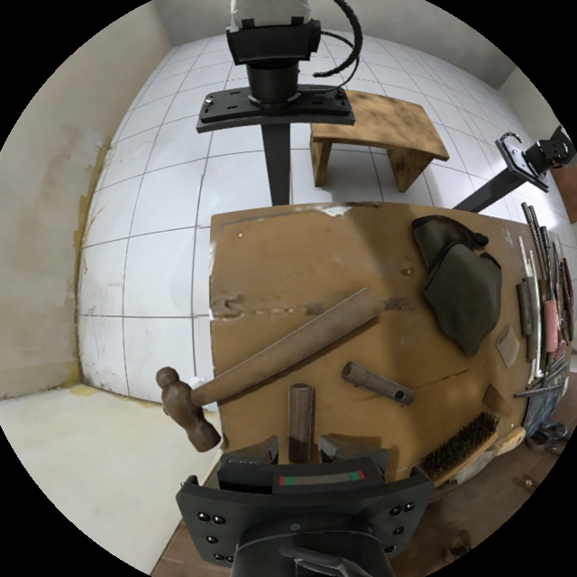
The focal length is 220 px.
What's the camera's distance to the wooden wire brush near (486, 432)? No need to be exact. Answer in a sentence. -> It's 14 cm away.
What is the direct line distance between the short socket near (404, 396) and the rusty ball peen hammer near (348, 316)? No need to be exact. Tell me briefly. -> approx 9 cm
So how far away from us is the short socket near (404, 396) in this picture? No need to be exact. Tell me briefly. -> Approximately 16 cm.
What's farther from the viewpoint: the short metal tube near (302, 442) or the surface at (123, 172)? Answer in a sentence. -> I'd go with the surface at (123, 172).
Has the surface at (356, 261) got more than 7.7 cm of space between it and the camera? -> yes
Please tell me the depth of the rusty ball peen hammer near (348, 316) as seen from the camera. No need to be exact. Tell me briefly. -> Somewhere near 16 cm.
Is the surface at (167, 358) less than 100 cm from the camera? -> yes
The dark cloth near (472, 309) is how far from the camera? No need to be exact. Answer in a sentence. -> The depth is 16 cm.
